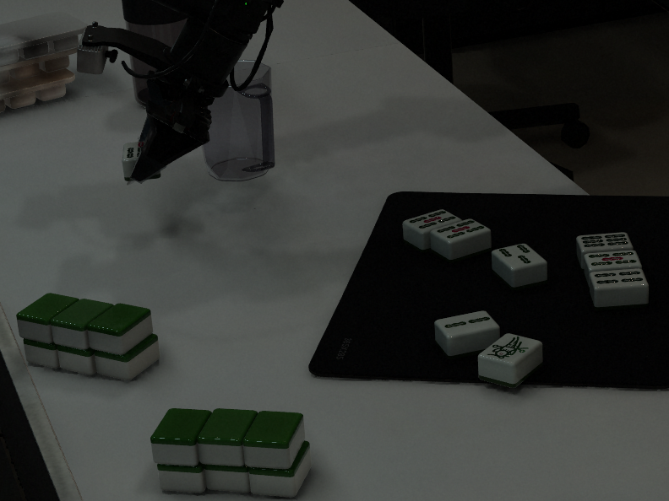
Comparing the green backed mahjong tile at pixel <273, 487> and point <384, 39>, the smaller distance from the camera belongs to the green backed mahjong tile at pixel <273, 487>.
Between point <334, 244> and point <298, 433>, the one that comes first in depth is point <298, 433>.
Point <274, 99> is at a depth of 2.10 m.
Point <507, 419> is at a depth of 1.42 m.
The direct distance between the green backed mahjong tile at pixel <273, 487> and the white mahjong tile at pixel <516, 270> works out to 0.36 m.
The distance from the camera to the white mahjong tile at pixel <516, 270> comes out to 1.60 m.
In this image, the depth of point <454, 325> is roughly 1.51 m.
